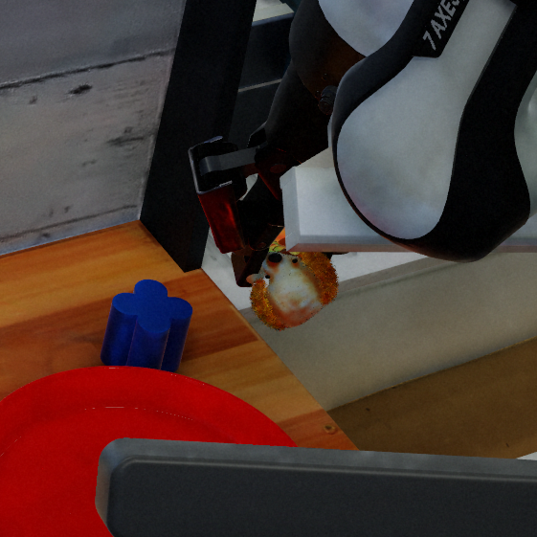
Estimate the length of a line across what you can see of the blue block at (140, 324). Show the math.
True span ≈ 4.3 cm
Opposite edges: (108, 317), (186, 335)
Span in the image = sqrt((186 - 108)^2 + (335 - 317)^2) = 80 px
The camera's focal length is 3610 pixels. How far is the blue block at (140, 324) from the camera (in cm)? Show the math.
Depth = focal length * true span / span in the image = 3610 * 4.3 / 80 = 194.0 cm
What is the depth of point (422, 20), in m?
1.503
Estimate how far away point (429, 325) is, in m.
2.090
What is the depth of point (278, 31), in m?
2.028
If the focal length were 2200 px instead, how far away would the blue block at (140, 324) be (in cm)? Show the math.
Depth = focal length * true span / span in the image = 2200 * 4.3 / 80 = 118.2 cm
